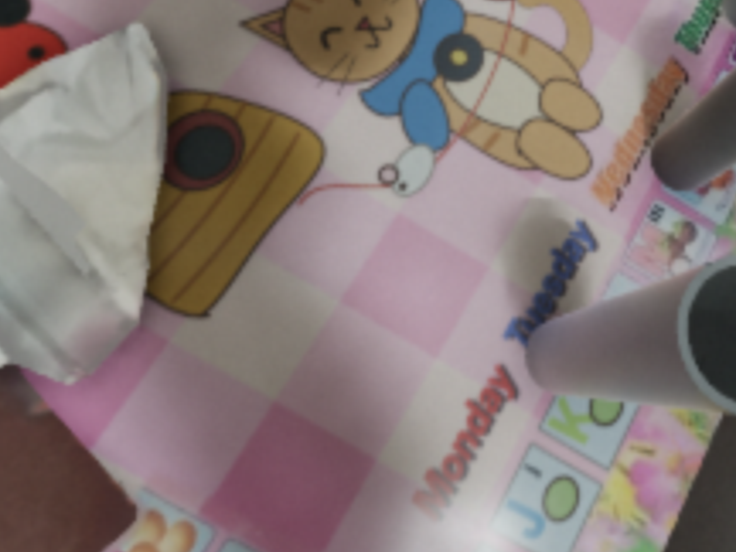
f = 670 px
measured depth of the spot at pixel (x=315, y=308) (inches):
9.8
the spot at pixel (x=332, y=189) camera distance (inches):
10.0
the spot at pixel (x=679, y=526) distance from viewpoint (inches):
13.3
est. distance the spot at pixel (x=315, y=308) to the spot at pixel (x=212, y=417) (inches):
1.8
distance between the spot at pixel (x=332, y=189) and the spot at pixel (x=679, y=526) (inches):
10.0
